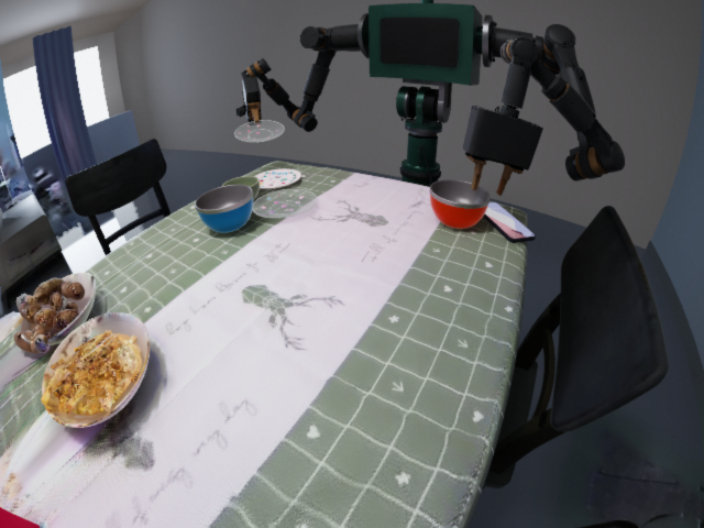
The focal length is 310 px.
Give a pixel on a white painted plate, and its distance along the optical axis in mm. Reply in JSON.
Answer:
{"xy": [282, 175], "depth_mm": 830}

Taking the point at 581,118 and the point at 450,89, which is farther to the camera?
the point at 450,89

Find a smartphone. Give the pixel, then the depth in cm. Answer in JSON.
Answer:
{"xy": [519, 233], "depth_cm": 55.5}

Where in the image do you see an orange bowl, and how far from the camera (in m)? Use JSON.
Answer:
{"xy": [468, 205], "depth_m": 0.526}

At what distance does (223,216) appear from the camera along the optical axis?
545 millimetres

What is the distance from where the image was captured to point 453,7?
1.987 feet

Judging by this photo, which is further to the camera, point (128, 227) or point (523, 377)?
point (128, 227)

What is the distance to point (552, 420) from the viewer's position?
0.281 m

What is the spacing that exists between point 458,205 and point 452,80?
0.468 metres

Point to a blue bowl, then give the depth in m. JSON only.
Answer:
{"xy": [231, 213], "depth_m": 0.550}

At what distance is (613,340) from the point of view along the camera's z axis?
27.2cm

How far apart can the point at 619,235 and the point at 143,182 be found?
54.81 inches

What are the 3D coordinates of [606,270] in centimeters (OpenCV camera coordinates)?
(39.8, 0.9, 37.1)

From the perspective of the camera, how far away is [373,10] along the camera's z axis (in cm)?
71.1

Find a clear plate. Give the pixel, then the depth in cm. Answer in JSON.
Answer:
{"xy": [287, 207], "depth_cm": 66.6}

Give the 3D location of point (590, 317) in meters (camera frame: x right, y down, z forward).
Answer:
(0.353, 0.079, 0.361)

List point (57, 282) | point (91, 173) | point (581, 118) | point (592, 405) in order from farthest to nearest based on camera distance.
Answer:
point (91, 173), point (581, 118), point (57, 282), point (592, 405)

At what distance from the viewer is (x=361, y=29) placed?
0.766m

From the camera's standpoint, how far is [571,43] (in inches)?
19.76

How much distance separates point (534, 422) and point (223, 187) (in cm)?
72.7

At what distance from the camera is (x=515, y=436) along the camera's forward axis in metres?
0.386

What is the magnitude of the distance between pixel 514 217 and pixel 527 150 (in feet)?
0.544

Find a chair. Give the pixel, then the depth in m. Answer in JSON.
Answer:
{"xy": [606, 311], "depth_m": 0.323}
